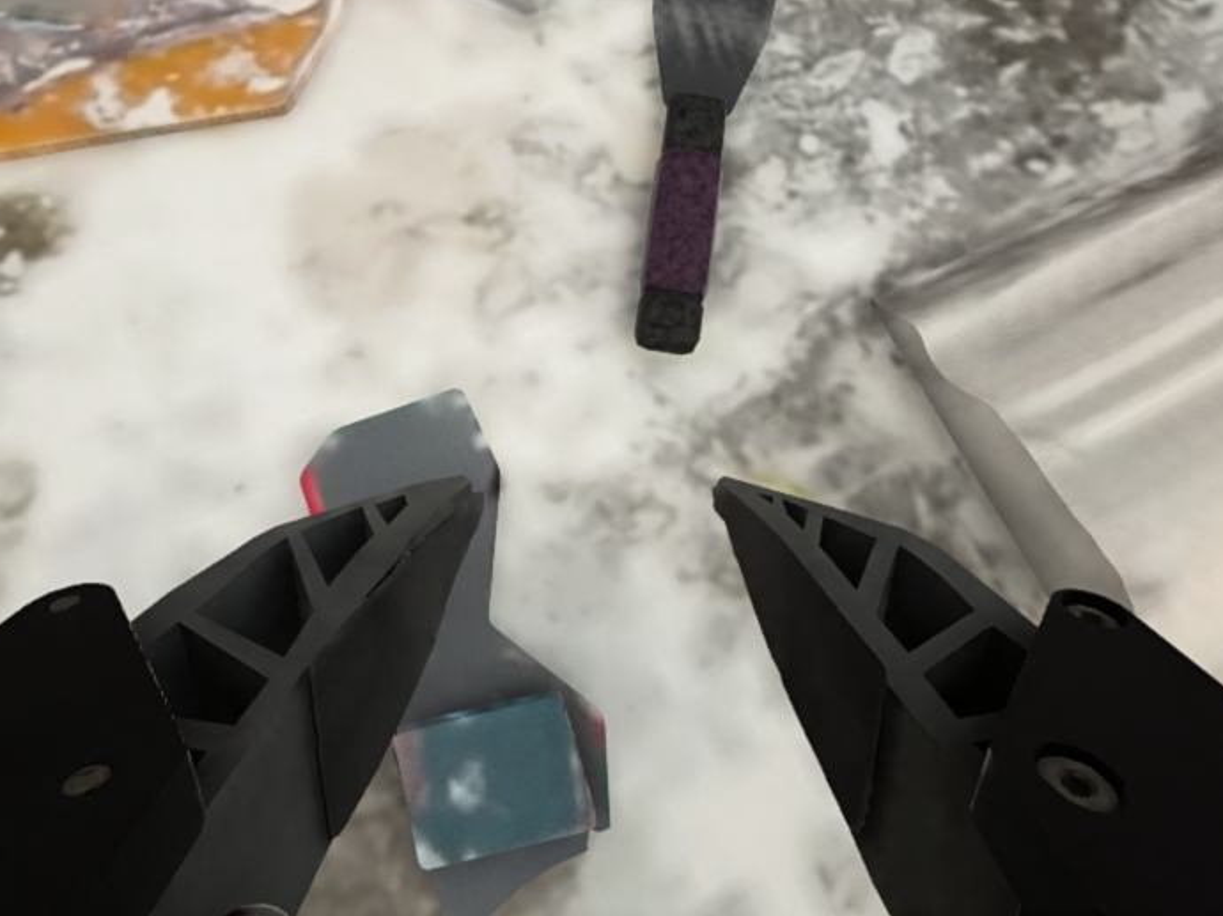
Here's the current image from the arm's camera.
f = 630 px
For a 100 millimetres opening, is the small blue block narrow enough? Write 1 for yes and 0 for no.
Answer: 1
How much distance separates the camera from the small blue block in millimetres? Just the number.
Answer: 145
